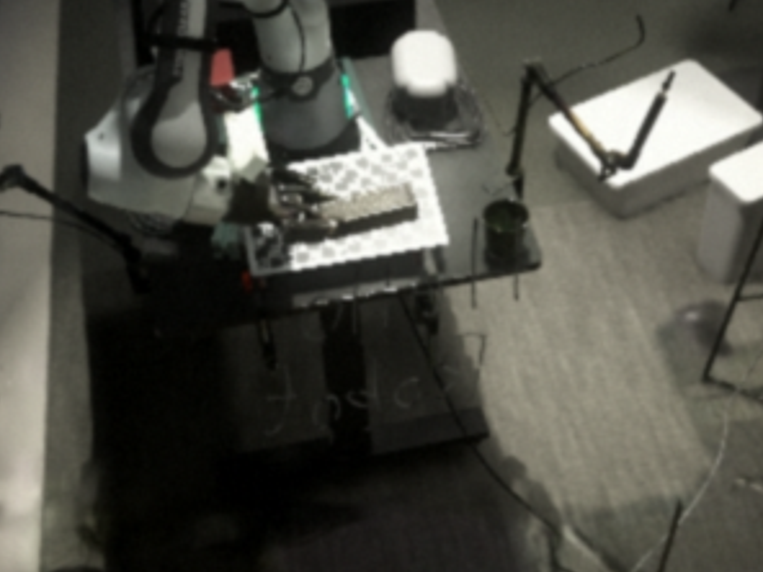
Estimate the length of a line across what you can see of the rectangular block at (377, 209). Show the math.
Actual size ≈ 10.2 cm
Endpoints: (343, 217), (417, 200)
Size in pixels = √((417 - 343)² + (217 - 200)²) = 76 px
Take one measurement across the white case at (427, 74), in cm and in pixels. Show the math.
Actual size ≈ 10.8 cm
Endpoints: (391, 74), (456, 74)
Size in pixels = 456 - 391 = 65 px
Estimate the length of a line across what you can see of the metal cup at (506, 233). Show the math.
Actual size ≈ 9.4 cm
Endpoints: (506, 198), (506, 259)
Size in pixels = 259 - 198 = 61 px
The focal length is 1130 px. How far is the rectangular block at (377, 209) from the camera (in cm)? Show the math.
Depth = focal length · actual size / size in pixels = 1130 · 10.2 / 76 = 151.7 cm
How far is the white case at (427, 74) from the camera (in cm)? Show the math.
Depth = focal length · actual size / size in pixels = 1130 · 10.8 / 65 = 187.8 cm
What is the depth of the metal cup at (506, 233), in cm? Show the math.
Depth = focal length · actual size / size in pixels = 1130 · 9.4 / 61 = 174.1 cm
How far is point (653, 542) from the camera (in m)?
2.264
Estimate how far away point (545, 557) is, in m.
2.257
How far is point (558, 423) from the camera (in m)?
2.458
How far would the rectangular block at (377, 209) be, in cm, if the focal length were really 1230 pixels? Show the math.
Depth = focal length · actual size / size in pixels = 1230 · 10.2 / 76 = 165.1 cm
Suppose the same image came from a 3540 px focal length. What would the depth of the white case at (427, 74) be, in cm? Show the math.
Depth = focal length · actual size / size in pixels = 3540 · 10.8 / 65 = 588.2 cm
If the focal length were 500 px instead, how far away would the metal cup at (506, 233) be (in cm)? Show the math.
Depth = focal length · actual size / size in pixels = 500 · 9.4 / 61 = 77.0 cm
